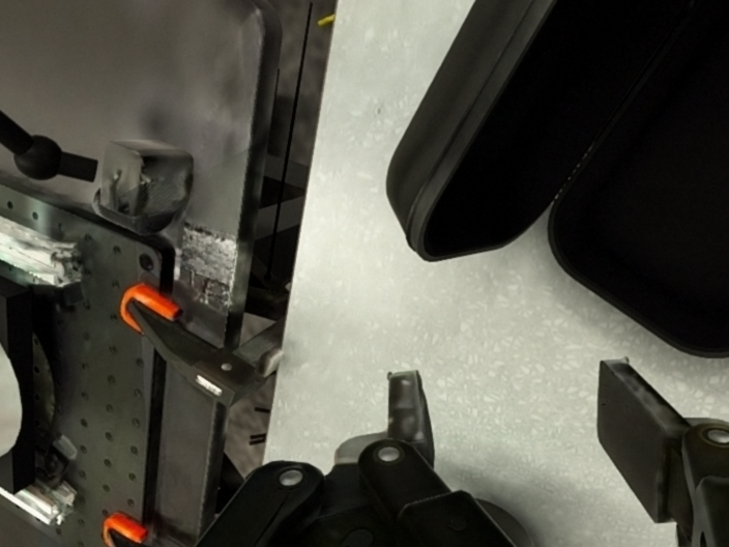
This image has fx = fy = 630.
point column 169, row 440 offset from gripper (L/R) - left: 18.9 centimetres
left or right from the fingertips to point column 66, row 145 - left
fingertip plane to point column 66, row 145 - 28.7 centimetres
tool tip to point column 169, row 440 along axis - 26.9 centimetres
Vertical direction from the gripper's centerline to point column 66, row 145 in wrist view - up
